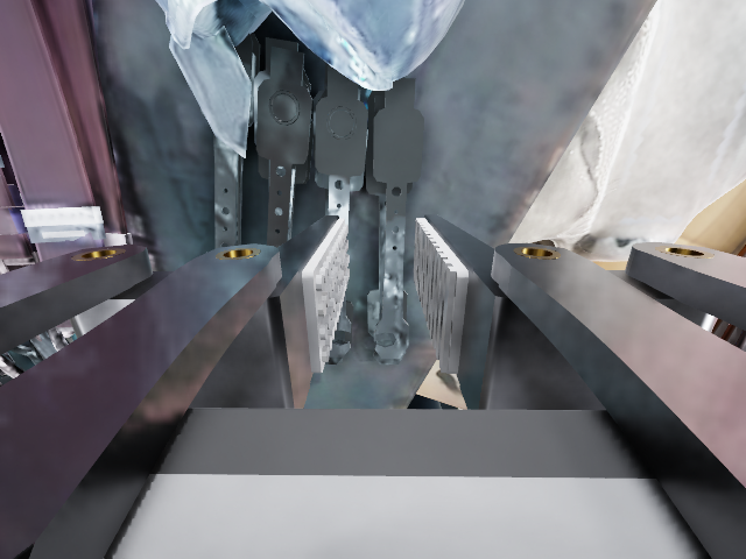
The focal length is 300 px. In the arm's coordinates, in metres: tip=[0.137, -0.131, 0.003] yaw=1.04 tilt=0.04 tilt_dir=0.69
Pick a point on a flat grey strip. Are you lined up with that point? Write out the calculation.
Flat grey strip: at (275, 127)
Going straight down, the gripper lands at: (375, 208)
Gap right in the image ≈ -0.053 m
Gap up in the image ≈ 0.045 m
Image right, in the arm's axes = (cos(yaw), sin(yaw)) = (cos(1.04), sin(1.04)) = (0.506, 0.862)
Image up, in the arm's axes = (-sin(yaw), cos(yaw)) = (-0.862, 0.506)
Move = gap right · image right + gap up · image up = -0.053 · (0.506, 0.862) + 0.045 · (-0.862, 0.506) = (-0.066, -0.023) m
Target = tip + move = (0.137, -0.131) + (-0.066, -0.023) = (0.071, -0.154) m
Distance to move = √((-0.066)² + (-0.023)²) = 0.070 m
Lined up (within 0.02 m)? 0.070 ≥ 0.02, so no
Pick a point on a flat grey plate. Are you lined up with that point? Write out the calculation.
Flat grey plate: at (382, 192)
Going straight down, the gripper lands at: (375, 208)
Gap right in the image ≈ 0.005 m
Gap up in the image ≈ 0.010 m
Image right, in the arm's axes = (cos(yaw), sin(yaw)) = (cos(1.04), sin(1.04)) = (0.506, 0.862)
Image up, in the arm's axes = (-sin(yaw), cos(yaw)) = (-0.862, 0.506)
Move = gap right · image right + gap up · image up = 0.005 · (0.506, 0.862) + 0.010 · (-0.862, 0.506) = (-0.006, 0.009) m
Target = tip + move = (0.137, -0.131) + (-0.006, 0.009) = (0.131, -0.122) m
Distance to move = √((-0.006)² + 0.009²) = 0.011 m
Lined up (within 0.02 m)? 0.011 < 0.02, so yes
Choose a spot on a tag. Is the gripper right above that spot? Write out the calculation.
Tag: at (288, 44)
Going straight down, the gripper lands at: (375, 208)
Gap right in the image ≈ -0.043 m
Gap up in the image ≈ 0.083 m
Image right, in the arm's axes = (cos(yaw), sin(yaw)) = (cos(1.04), sin(1.04)) = (0.506, 0.862)
Image up, in the arm's axes = (-sin(yaw), cos(yaw)) = (-0.862, 0.506)
Move = gap right · image right + gap up · image up = -0.043 · (0.506, 0.862) + 0.083 · (-0.862, 0.506) = (-0.093, 0.005) m
Target = tip + move = (0.137, -0.131) + (-0.093, 0.005) = (0.044, -0.126) m
Distance to move = √((-0.093)² + 0.005²) = 0.093 m
Lined up (within 0.02 m)? 0.093 ≥ 0.02, so no
